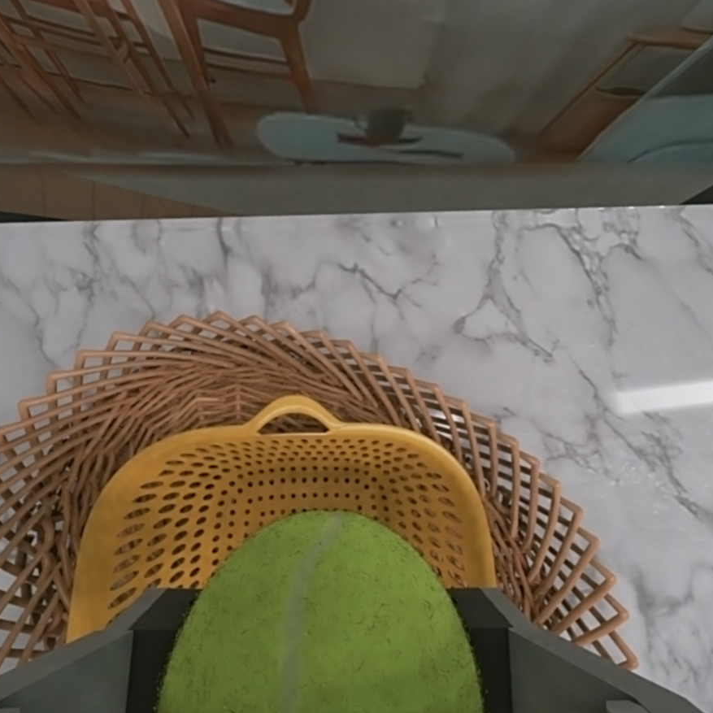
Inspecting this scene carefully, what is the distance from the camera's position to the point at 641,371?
23.7cm

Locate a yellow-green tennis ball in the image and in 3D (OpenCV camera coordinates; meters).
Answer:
(289, 651), at (-0.010, 0.044, 0.039)

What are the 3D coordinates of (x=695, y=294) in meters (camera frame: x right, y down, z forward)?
(0.273, -0.047, 0.257)

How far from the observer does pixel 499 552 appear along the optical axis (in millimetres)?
171

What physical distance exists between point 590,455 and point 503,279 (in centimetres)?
14.6

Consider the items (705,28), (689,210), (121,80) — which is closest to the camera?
(689,210)

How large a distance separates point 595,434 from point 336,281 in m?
0.223

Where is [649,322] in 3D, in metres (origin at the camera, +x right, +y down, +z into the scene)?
(0.230, -0.024, 0.247)

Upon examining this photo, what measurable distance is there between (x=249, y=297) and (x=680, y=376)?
336 millimetres

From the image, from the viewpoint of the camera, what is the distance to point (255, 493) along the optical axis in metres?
0.168

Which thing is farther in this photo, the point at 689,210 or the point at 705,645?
the point at 689,210

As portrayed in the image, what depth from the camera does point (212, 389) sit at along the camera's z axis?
0.186 metres

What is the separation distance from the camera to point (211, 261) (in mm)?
215

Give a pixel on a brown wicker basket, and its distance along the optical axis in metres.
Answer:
(291, 375), 0.172 metres

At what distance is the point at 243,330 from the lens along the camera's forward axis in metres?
0.141

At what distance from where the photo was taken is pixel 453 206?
60.0cm

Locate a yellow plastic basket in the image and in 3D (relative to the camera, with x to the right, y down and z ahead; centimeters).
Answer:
(141, 467), at (-8.6, 4.5, 10.6)

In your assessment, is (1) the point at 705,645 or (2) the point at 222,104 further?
(2) the point at 222,104

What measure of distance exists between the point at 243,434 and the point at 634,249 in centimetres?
33.2

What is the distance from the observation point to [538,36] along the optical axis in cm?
33.6
